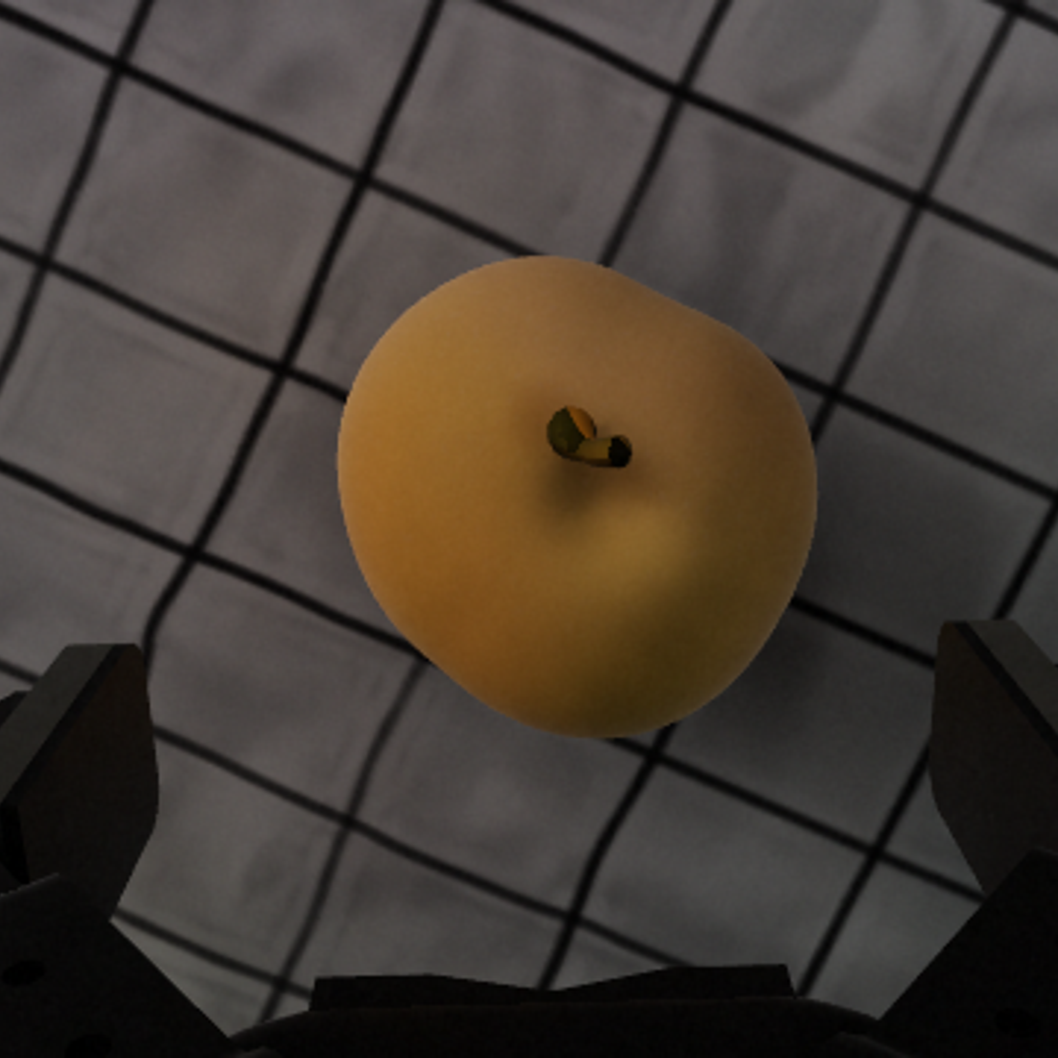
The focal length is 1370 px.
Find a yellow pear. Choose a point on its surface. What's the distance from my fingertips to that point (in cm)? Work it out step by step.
Where the fingertips would meet: at (542, 689), depth ≈ 15.5 cm
Yellow pear: at (512, 456), depth ≈ 18.7 cm
Forward = object depth - fingertip depth = 18.7 - 15.5 = 3.2 cm
Right of the fingertips ≈ -0.4 cm
Down from the fingertips ≈ -2.8 cm
Straight-line distance = √(forward² + right² + down²) = √(3.2² + (-0.4)² + (-2.8)²) = 4.3 cm
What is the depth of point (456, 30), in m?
0.250
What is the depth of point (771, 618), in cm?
20.8
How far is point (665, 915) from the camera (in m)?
0.272
